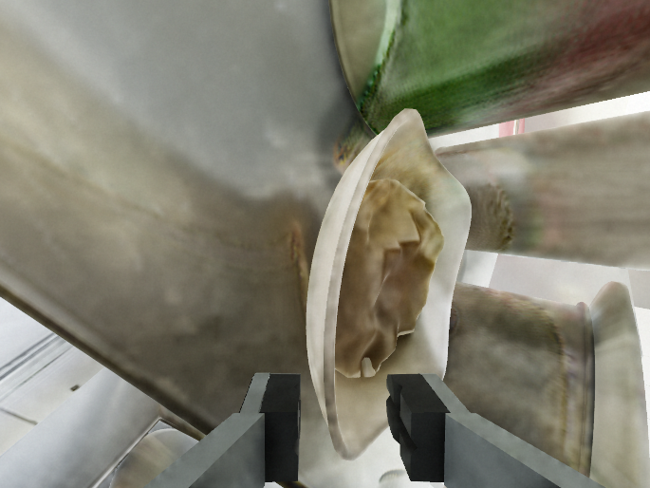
1. For this image, determine the depth of point 101,354. In meters, please. A rough figure will do. Digits only.
0.06
2. what is distance of point 368,413 to the camera
In meters, please. A rough figure will do. Digits only.
0.12
3. Need to know the nearer one: point 102,252 or point 428,65.
point 102,252
4. What's the depth to point 277,252? In meters, please. A rough figure will do. Digits only.
0.11
5. What's the depth of point 533,59 in this frame? In meters, please. A rough figure will do. Digits only.
0.09
6. What's the camera's distance to point 466,12? In meters, please. A rough figure will do. Digits only.
0.08
7. How far from point 466,12 is point 368,413? In meters, please. A rough figure will do. Digits only.
0.18
8. Report the point-to-point distance between point 428,65 and point 101,354. In meters, please. A rough figure will do. Digits only.
0.17
